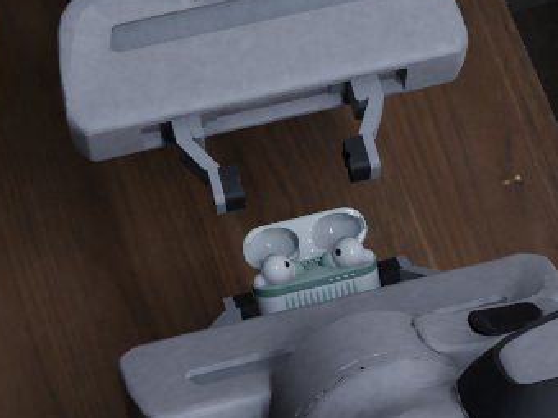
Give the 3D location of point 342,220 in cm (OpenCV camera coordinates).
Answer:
(3.1, 0.6, 86.1)

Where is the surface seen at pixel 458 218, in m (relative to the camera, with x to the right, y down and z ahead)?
(0.112, 0.006, 1.108)

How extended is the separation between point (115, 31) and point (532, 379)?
338 millimetres

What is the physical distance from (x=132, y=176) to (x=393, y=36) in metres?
0.298

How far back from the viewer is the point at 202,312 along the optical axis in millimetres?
1085

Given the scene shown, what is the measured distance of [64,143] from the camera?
112.9 cm

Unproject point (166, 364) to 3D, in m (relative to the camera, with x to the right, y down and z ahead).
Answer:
(-0.049, 0.068, 0.770)

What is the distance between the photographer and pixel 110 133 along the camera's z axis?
2.809ft

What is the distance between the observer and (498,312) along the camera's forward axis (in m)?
0.728

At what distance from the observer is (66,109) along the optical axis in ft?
2.805

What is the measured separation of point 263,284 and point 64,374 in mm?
271

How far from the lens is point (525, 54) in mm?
1153

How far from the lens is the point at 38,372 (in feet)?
3.513

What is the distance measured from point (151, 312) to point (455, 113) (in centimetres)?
23.3

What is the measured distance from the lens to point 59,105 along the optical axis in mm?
1139

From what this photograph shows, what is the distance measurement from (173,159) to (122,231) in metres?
0.058

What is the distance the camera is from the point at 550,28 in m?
2.152

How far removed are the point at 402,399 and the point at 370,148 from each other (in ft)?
0.716
